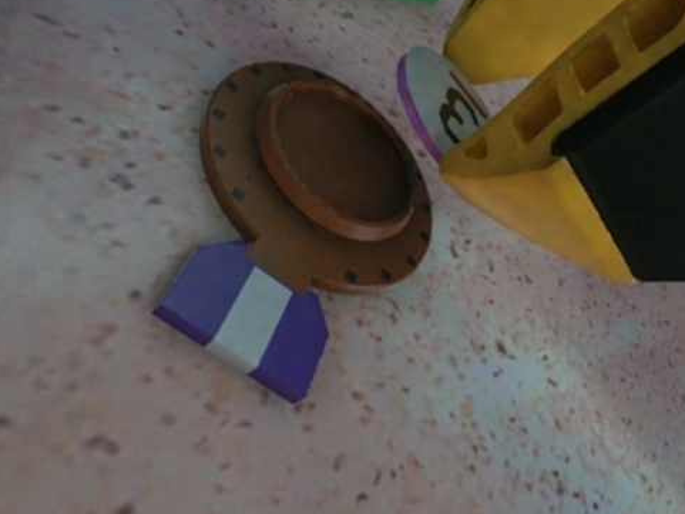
From the viewpoint of this photo, the bronze medal at pixel column 305, row 147 is 14 cm away.
The point at column 265, row 419 lies at a distance from the bronze medal at pixel column 305, row 147 of about 7 cm.
From the viewpoint of this photo, the point at column 32, row 182 is 11 cm away.
Looking through the camera, the point at column 316, row 306 is about 13 cm away.
The image puts the point at column 143, row 326 at a depth of 11 cm.
When the point at column 136, row 6 and the point at column 147, row 257 are compared by camera distance, the farther is the point at column 136, row 6.
